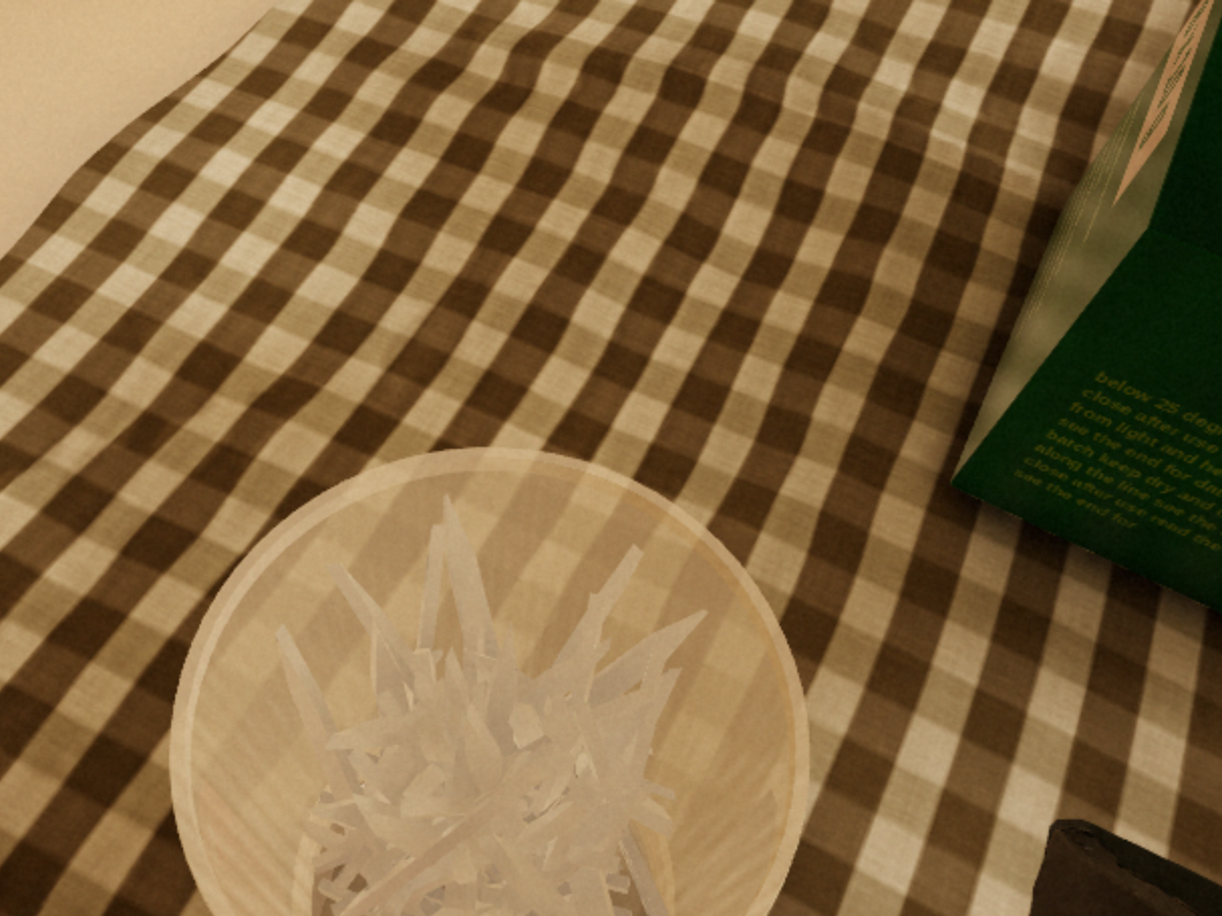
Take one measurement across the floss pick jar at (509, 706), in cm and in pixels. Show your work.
True span ≈ 6.4 cm
Edge pixels: (173, 706), (805, 706)
Span in the image = 805 − 173 = 632 px
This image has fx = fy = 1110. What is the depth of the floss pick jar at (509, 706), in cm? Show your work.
Depth = focal length × true span / span in the image = 1110 × 6.4 / 632 = 11.2 cm
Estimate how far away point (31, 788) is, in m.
0.193
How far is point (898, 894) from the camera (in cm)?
18.6
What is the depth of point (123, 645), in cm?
20.8
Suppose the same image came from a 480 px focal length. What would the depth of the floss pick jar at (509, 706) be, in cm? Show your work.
Depth = focal length × true span / span in the image = 480 × 6.4 / 632 = 4.9 cm
